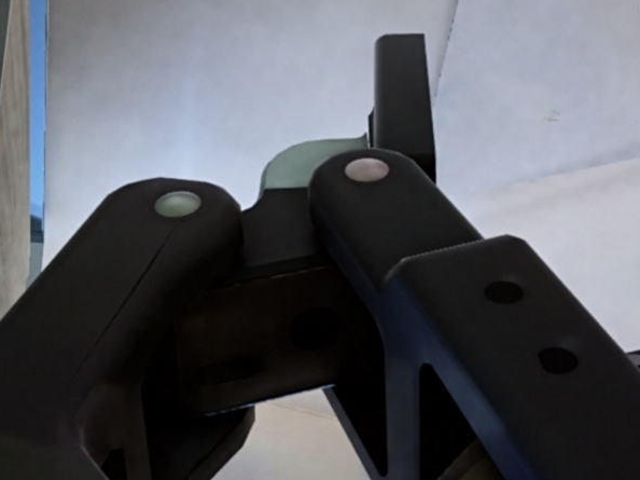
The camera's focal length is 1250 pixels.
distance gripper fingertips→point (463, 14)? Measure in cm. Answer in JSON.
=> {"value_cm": 9.6}
